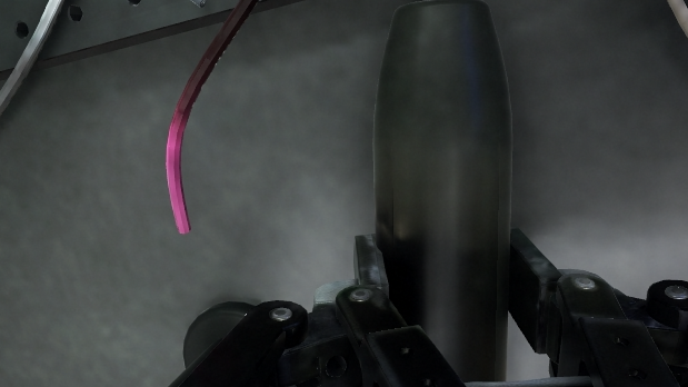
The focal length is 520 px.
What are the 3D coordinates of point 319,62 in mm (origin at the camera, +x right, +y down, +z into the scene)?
(-9, -46, 184)

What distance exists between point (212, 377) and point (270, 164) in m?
0.112

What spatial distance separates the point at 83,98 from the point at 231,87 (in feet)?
0.219

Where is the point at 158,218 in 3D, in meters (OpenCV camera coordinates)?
(-0.078, 0.010, 0.217)

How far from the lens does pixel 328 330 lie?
118 mm

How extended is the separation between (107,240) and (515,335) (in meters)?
0.173

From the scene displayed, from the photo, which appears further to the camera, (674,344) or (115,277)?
(115,277)

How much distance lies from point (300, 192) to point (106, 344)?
4.92 inches

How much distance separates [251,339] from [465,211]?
0.062 meters

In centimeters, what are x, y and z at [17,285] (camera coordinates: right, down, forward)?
(-15.5, 4.4, 24.7)

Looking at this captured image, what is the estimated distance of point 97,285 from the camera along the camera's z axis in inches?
9.23

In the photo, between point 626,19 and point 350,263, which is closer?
point 626,19

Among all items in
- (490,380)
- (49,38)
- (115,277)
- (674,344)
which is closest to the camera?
(674,344)

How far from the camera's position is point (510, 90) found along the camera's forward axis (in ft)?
0.558

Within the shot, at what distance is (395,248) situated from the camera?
0.142 metres

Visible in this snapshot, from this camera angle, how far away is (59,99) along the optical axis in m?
0.216

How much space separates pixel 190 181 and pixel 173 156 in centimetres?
7.4

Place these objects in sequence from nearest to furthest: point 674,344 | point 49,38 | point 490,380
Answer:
1. point 674,344
2. point 490,380
3. point 49,38

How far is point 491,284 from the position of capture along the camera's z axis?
140 millimetres

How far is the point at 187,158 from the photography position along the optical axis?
207 mm

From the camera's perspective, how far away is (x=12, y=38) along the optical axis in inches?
7.71

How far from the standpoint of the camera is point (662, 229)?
0.552 ft

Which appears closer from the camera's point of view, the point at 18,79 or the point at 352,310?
the point at 352,310
